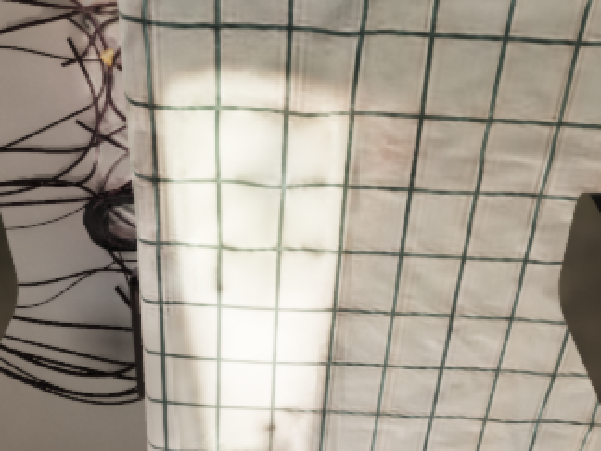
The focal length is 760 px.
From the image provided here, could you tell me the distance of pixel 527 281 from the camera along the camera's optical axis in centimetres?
48.2

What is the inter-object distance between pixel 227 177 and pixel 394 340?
0.539 feet

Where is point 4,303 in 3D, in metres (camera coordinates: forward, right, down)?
(0.116, -0.045, 0.012)

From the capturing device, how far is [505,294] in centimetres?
48.9

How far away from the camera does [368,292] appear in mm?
490

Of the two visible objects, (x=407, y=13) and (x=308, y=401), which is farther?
(x=308, y=401)

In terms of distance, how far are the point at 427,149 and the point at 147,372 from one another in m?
0.256

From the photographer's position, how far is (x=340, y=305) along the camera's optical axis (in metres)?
0.497

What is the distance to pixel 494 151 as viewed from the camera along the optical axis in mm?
430

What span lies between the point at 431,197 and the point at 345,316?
10.5 centimetres

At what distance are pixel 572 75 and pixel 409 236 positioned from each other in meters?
0.133

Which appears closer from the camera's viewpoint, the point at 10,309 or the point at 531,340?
the point at 10,309

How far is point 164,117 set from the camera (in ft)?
1.388

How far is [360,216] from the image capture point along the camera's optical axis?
1.500ft

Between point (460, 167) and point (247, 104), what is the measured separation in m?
0.128

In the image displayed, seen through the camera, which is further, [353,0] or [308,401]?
[308,401]

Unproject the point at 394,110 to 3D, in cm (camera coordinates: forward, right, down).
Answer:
(41.7, 5.2, -6.4)

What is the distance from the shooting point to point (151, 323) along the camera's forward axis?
510mm

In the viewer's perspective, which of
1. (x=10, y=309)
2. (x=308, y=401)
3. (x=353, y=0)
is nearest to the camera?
(x=10, y=309)

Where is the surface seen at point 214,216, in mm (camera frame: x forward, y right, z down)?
(460, -52, -6)

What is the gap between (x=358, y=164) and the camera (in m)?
0.437

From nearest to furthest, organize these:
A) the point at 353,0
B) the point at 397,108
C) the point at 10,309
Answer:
the point at 10,309 → the point at 353,0 → the point at 397,108

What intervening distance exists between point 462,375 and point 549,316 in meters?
0.075
